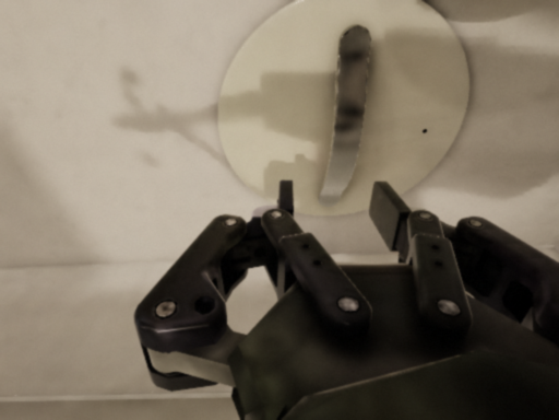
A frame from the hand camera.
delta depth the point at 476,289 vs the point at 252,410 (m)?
0.058 meters farther.
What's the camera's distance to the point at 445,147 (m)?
0.266 meters.
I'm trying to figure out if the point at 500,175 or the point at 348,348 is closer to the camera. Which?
It looks like the point at 348,348 is nearer.
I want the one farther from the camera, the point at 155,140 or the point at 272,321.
Probably the point at 155,140.
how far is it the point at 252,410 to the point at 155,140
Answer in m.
roughly 0.251 meters
